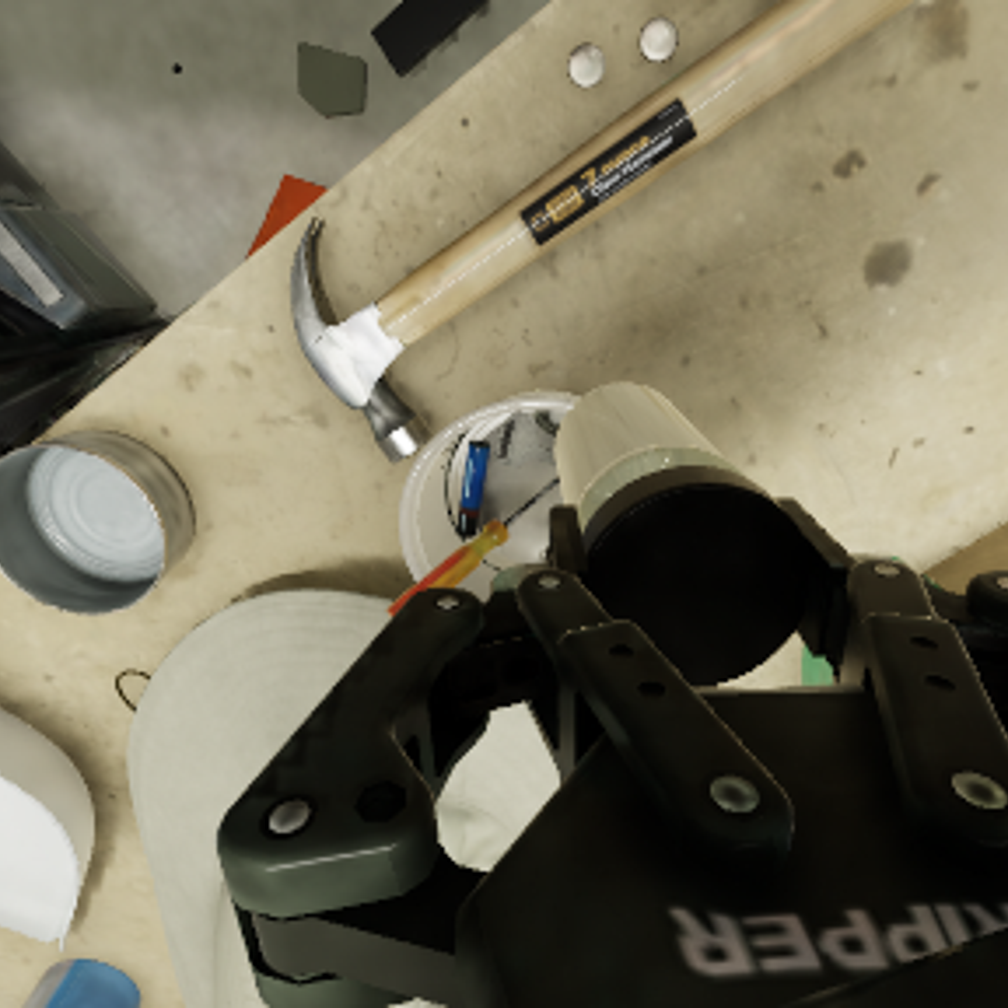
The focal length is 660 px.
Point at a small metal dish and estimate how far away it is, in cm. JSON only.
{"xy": [50, 523], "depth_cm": 33.7}
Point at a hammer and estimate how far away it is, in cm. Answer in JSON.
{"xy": [467, 278], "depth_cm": 27.5}
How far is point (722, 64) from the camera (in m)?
0.25
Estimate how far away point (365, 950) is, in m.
0.07
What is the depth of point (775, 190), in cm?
28.1
